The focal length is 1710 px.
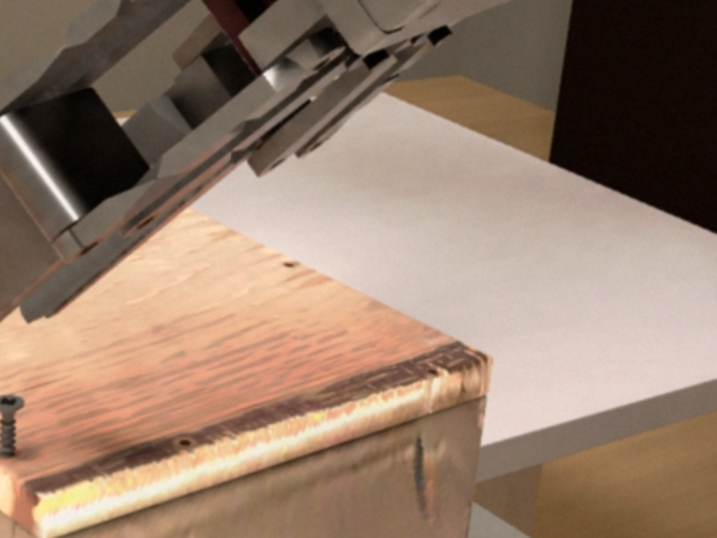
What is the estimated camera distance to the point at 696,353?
1.14 m

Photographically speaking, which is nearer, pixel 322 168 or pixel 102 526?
pixel 102 526

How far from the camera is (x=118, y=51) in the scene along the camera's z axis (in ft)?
1.02

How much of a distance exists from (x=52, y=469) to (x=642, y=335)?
0.81 meters

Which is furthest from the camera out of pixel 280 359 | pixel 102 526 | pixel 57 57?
pixel 280 359

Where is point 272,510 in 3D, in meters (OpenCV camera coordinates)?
(-0.022, 0.061, 0.433)

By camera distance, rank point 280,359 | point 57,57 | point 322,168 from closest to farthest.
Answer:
point 57,57
point 280,359
point 322,168

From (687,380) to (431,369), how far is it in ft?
2.16

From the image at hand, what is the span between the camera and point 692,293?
4.074ft

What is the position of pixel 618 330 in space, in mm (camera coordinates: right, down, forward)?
(177, 42, 1161)

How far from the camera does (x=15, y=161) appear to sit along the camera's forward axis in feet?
0.98

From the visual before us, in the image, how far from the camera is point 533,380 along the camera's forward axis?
106.8 cm

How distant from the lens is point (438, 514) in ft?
1.59

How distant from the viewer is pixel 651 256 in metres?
1.31

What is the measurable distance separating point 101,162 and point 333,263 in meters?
0.92

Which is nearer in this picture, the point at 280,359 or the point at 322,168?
the point at 280,359

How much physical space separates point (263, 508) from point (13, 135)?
0.527 ft

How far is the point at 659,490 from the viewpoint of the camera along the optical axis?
216.4 centimetres

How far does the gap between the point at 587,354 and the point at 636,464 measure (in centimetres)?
115.0

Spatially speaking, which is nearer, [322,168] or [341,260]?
[341,260]

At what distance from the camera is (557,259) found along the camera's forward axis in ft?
4.21

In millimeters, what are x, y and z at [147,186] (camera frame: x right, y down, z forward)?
(-36, -14, 293)

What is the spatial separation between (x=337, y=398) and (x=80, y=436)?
0.07 metres
